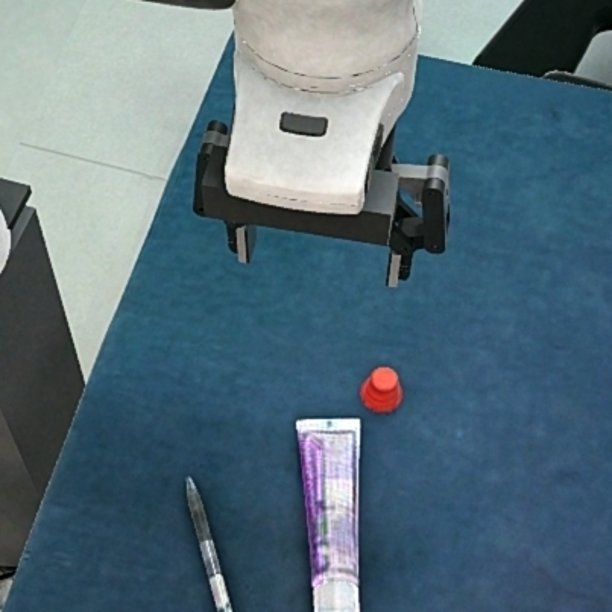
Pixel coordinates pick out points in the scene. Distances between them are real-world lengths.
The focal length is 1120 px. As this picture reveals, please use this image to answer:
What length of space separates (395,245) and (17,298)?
485mm

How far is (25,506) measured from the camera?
1.269 m

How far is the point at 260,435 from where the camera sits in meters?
0.892

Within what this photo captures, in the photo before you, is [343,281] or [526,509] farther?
[343,281]

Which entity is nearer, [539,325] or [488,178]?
[539,325]

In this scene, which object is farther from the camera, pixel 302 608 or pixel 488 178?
pixel 488 178

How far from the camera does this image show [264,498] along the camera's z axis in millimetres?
864

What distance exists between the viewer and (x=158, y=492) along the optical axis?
0.864 meters

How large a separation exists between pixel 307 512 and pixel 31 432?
0.416m

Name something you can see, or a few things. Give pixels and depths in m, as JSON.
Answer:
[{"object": "small red tapered cylinder", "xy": [381, 392], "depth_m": 0.889}]

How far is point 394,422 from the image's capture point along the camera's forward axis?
902mm

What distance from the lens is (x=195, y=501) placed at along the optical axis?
85.0 centimetres

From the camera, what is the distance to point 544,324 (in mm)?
956

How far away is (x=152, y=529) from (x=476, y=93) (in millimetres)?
529

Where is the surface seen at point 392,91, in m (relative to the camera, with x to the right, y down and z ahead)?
(0.039, -0.098, 0.512)

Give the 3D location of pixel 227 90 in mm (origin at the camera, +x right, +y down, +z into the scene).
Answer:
(-76, -208, 1084)

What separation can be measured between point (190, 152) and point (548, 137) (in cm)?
33.9

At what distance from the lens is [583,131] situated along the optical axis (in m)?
1.072
